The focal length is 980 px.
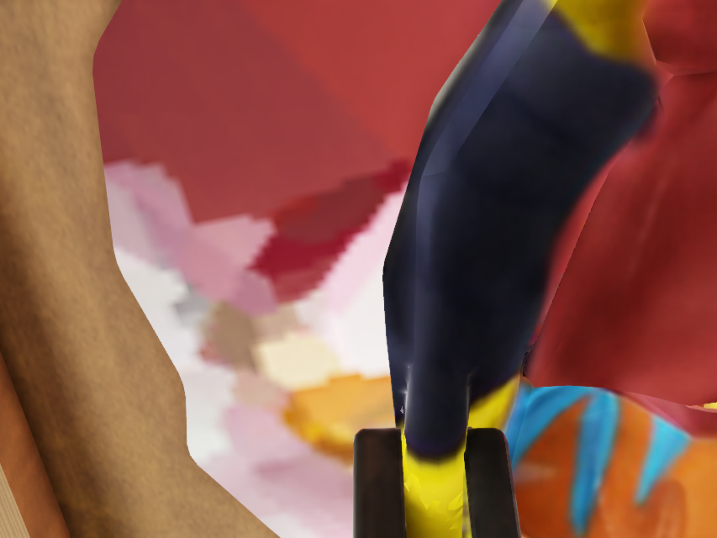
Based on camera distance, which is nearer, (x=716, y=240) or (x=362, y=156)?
(x=716, y=240)

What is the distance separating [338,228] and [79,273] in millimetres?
62

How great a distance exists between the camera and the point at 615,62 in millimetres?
124

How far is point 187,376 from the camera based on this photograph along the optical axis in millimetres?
214

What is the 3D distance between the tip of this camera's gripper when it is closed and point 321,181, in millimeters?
73

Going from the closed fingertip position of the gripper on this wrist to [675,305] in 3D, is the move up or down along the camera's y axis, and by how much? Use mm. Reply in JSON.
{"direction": "up", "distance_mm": 23}

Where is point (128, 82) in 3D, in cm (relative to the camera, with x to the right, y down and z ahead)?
(-4.3, -3.5, 18.4)

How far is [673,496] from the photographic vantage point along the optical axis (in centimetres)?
15.3

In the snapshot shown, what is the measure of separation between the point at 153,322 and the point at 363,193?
0.05 metres

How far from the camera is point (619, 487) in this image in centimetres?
15.4

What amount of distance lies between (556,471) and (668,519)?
2.4 centimetres

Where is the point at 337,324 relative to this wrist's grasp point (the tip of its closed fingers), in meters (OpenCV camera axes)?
(-0.014, -0.017, 0.070)

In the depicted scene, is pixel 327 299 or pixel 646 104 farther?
pixel 327 299

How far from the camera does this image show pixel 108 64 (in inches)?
7.17

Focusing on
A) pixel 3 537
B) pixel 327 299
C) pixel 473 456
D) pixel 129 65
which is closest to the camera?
pixel 473 456

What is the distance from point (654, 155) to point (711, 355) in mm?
32

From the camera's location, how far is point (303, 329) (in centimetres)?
20.7

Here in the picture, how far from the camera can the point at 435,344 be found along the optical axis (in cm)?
12.8

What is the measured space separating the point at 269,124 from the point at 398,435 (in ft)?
0.26

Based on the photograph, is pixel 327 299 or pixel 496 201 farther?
pixel 327 299

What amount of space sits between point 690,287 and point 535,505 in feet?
0.13

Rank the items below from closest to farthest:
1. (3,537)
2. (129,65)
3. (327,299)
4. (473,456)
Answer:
(473,456)
(129,65)
(327,299)
(3,537)

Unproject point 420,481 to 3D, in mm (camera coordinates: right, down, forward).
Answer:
(8, 27, 124)

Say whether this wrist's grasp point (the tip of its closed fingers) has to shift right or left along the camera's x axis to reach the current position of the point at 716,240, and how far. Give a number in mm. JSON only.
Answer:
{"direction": "right", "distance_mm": 39}

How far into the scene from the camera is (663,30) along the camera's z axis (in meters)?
0.12

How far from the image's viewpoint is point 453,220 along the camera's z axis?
129 millimetres

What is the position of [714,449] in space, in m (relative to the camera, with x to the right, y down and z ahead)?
(0.053, 0.027, 0.146)
